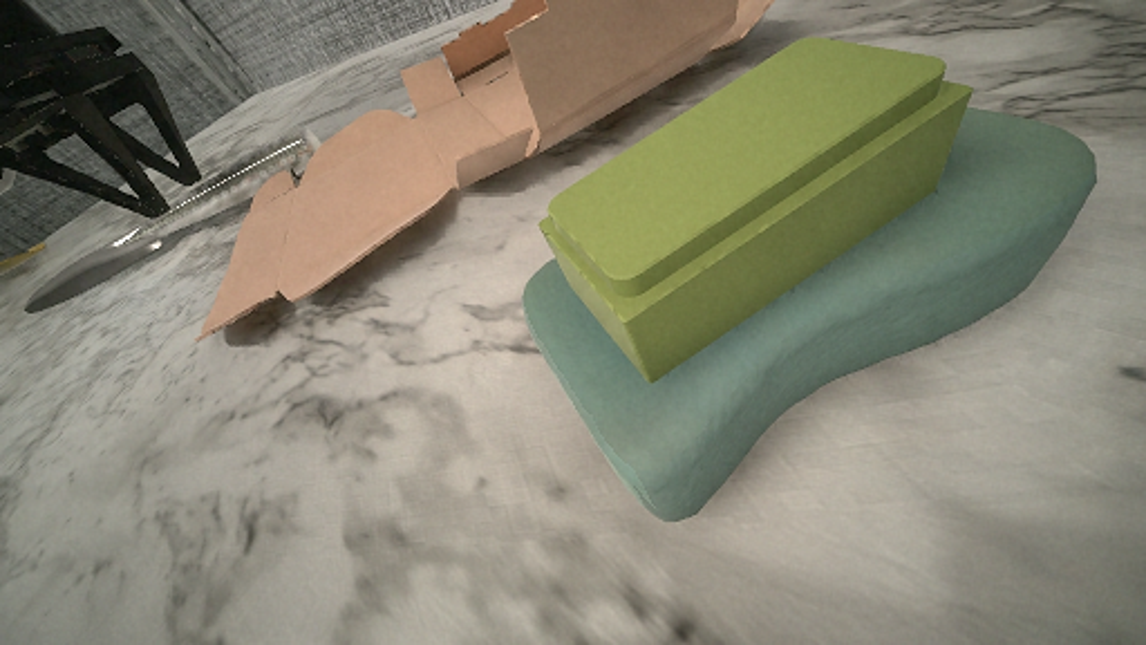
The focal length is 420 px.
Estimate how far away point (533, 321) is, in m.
0.095
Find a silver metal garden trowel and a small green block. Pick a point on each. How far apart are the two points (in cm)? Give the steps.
Silver metal garden trowel: at (229, 184), depth ≈ 32.4 cm
Small green block: at (618, 240), depth ≈ 6.2 cm
Gap in the image plane ≈ 29.0 cm
Depth gap = 32.4 - 6.2 = 26.2 cm
Straight-line distance = √(gap in the image plane² + depth gap²) = √(29.0² + 26.2²) = 39.1 cm
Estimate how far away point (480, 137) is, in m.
0.242
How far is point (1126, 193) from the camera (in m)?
0.095
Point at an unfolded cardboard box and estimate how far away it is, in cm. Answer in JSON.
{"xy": [408, 171], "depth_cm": 24.1}
